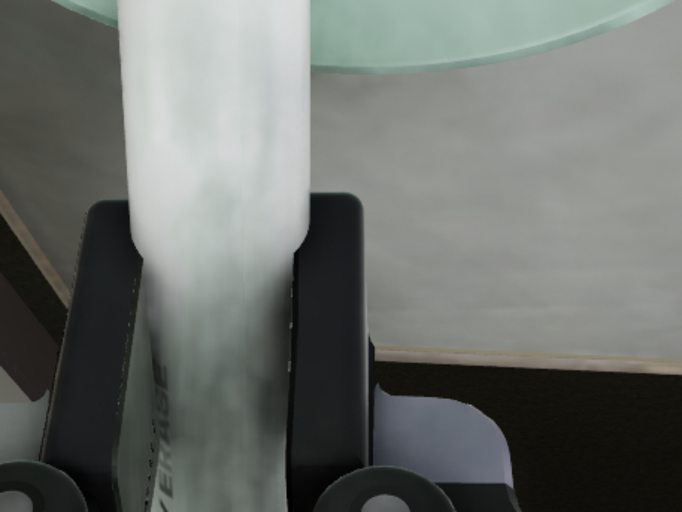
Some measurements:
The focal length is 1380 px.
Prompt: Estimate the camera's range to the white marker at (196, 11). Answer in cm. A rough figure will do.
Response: 12 centimetres

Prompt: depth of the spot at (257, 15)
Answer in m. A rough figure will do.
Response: 0.12 metres

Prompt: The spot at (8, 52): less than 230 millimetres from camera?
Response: no

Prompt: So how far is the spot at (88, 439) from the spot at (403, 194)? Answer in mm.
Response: 298 millimetres

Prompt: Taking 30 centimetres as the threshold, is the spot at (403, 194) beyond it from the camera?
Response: yes

